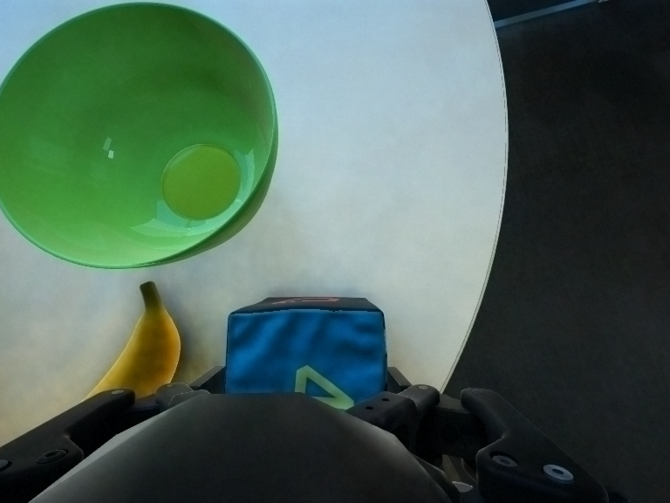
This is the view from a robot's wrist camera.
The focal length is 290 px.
distance from camera to the surface at <181, 320>: 22 cm
distance from camera to the green bowl @ <171, 182>: 23 cm
distance from camera to the surface at <335, 274>: 23 cm
